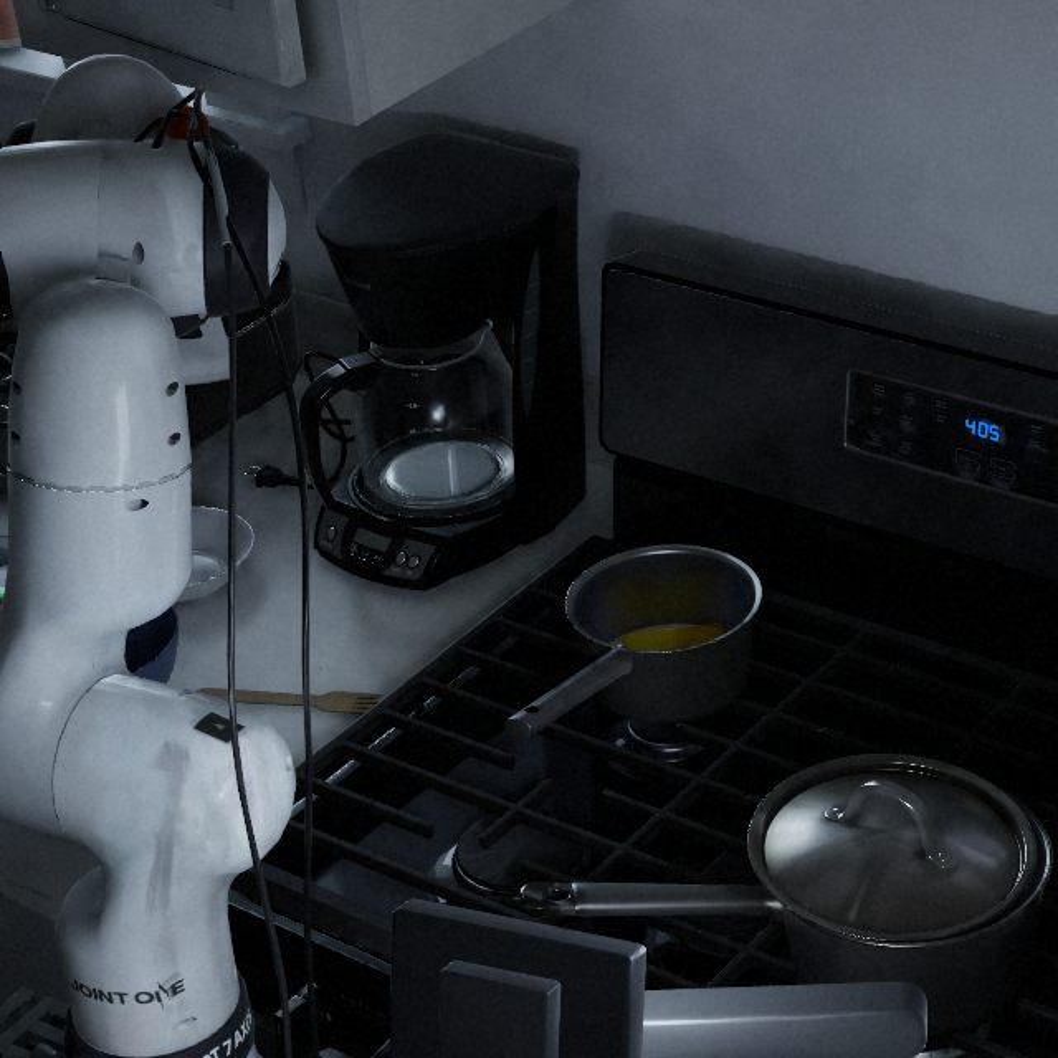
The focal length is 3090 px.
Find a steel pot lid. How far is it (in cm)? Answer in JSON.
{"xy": [814, 848], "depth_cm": 209.5}
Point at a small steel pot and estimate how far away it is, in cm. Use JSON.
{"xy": [724, 671], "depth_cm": 241.7}
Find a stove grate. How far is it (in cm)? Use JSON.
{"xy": [969, 662], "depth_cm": 246.8}
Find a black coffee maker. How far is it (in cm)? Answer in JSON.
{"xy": [478, 242], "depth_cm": 259.6}
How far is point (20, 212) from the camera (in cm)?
183.8
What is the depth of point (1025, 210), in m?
2.45
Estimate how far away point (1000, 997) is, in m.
2.08
